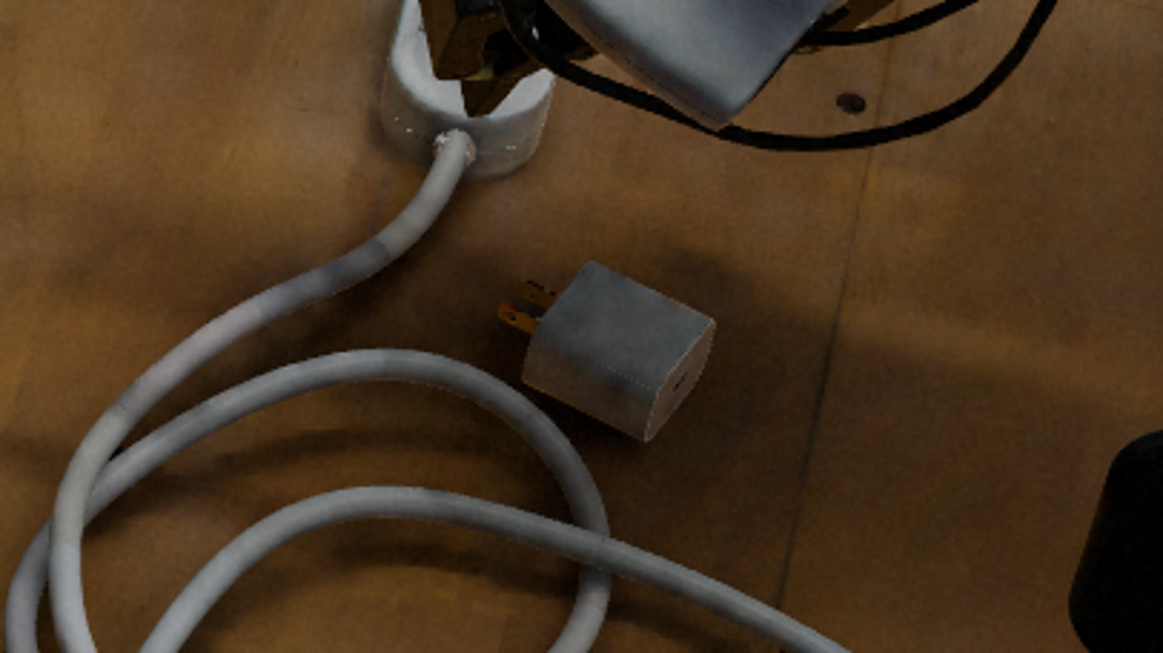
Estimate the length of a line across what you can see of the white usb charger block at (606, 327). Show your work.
Actual size ~ 4.2 cm
Opposite edges: (568, 403), (630, 280)
Size in the image = sqrt((630 - 568)**2 + (403 - 280)**2) = 138 px
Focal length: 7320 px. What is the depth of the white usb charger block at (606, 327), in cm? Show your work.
Depth = focal length * actual size / size in the image = 7320 * 4.2 / 138 = 222.8 cm
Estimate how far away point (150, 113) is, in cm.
222.2
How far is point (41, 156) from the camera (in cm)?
220.0
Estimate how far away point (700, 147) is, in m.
2.248
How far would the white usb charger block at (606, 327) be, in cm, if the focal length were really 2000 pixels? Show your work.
Depth = focal length * actual size / size in the image = 2000 * 4.2 / 138 = 60.9 cm
